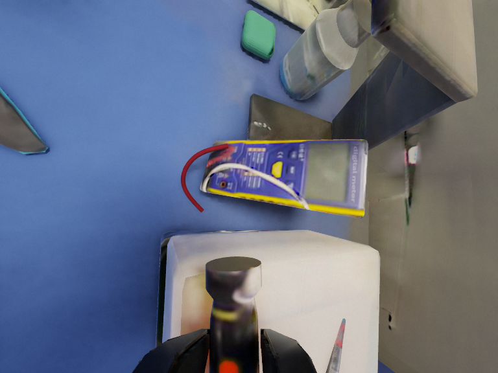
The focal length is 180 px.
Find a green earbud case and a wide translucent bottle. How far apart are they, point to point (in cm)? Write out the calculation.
Green earbud case: pixel (252, 38), depth ≈ 22.3 cm
Wide translucent bottle: pixel (316, 71), depth ≈ 21.9 cm
Gap in the image plane ≈ 9.1 cm
Depth gap = 22.3 - 21.9 = 0.4 cm
Total distance = sqrt(gap in the image plane^2 + depth gap^2) = sqrt(9.1^2 + 0.4^2) = 9.1 cm
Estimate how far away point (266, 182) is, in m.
0.167
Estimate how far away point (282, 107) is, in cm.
24.8
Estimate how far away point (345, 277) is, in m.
0.116
